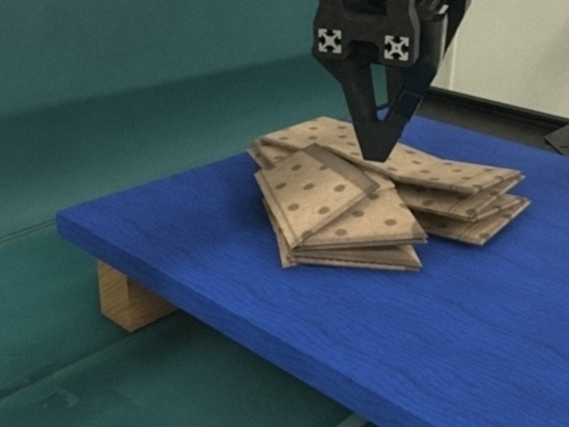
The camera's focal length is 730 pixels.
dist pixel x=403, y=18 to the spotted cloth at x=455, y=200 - 0.257 m.
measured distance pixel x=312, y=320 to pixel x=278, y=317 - 0.021 m.
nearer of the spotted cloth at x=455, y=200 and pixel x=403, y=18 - Pixel x=403, y=18.
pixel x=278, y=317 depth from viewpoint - 0.451 m.
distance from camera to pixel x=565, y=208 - 0.601 m.
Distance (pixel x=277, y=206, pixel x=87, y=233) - 0.143 m.
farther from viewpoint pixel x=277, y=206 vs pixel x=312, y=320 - Pixel x=277, y=206.
